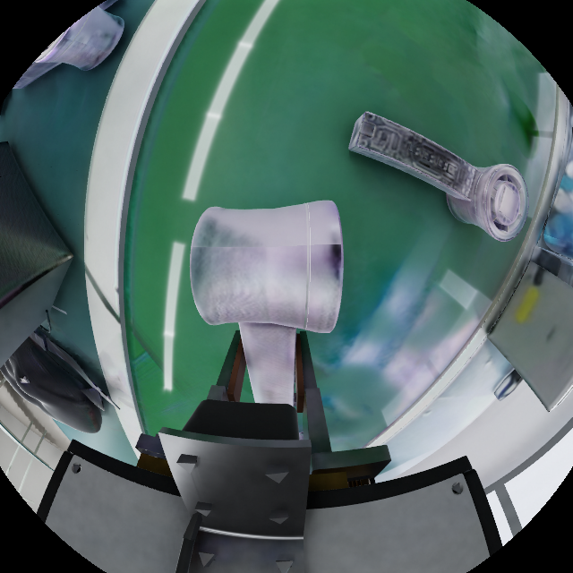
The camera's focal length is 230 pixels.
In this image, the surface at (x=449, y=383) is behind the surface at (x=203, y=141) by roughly 5.6 in.
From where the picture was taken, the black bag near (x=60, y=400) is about 7.4 in away.
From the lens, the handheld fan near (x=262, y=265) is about 3.1 in away.
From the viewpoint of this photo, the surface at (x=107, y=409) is 10.7 in away.
